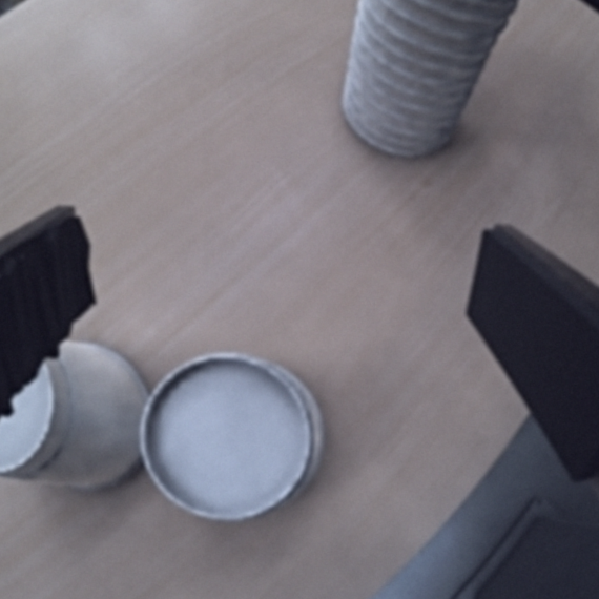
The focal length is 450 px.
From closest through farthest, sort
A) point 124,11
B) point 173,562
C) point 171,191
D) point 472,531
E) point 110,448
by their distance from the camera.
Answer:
point 110,448, point 173,562, point 171,191, point 124,11, point 472,531

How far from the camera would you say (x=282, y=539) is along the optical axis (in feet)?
0.733

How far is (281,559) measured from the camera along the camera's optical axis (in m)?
0.220

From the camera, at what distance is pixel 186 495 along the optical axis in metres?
0.149

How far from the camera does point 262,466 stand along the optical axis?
0.153 meters

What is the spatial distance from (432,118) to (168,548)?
0.980ft

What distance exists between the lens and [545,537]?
1.508 feet

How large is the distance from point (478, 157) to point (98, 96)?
298mm

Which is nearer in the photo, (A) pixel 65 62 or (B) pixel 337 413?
(B) pixel 337 413

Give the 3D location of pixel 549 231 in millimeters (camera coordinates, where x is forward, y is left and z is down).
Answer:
(287, -179, -42)

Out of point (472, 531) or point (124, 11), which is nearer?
point (124, 11)

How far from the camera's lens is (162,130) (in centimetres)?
29.5

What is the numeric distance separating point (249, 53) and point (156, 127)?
0.337ft

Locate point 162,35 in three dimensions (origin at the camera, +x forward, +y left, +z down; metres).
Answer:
(0.326, 0.118, -0.224)

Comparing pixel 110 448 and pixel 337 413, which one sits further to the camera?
pixel 337 413

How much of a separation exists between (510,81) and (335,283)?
0.247 meters

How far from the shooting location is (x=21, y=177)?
278 mm

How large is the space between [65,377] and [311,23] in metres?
0.339

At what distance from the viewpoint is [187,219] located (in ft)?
0.904

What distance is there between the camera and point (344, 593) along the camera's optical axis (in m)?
0.215

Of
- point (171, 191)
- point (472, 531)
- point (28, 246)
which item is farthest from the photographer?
point (472, 531)

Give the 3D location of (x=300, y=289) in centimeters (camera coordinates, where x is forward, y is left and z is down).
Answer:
(26.6, 0.0, -0.6)

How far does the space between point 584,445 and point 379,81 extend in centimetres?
24.8
